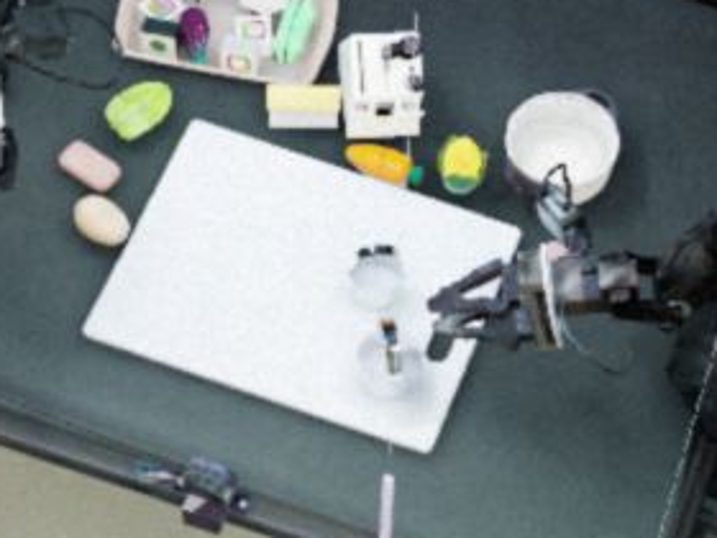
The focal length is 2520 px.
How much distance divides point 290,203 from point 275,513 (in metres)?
0.343

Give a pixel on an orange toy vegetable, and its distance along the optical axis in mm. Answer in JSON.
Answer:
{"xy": [362, 160], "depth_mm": 2559}

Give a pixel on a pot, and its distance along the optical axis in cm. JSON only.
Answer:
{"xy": [554, 119], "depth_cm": 261.0}

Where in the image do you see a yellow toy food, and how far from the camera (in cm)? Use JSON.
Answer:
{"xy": [469, 170], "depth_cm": 252.7}

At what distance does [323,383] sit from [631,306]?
32.7 cm

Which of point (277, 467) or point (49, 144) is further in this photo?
point (49, 144)

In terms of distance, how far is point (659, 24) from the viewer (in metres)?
2.699

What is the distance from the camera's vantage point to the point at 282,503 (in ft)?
7.819

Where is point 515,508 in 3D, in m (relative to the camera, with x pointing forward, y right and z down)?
(2.385, 0.149, 0.227)

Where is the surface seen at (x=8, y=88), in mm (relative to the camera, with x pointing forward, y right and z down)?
(2629, -360, -187)

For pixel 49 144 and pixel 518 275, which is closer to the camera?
pixel 518 275

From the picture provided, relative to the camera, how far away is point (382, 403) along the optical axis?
7.977 ft

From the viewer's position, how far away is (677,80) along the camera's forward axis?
8.724ft

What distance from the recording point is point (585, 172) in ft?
8.493

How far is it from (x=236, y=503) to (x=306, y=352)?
6.83 inches

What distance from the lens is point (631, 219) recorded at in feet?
8.411

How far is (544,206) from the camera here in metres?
2.357

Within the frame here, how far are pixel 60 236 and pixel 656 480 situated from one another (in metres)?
0.641

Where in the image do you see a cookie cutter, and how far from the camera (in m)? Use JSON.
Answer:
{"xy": [382, 334], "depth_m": 2.439}

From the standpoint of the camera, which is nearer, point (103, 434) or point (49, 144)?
point (103, 434)

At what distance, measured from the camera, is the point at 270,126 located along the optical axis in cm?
261.0
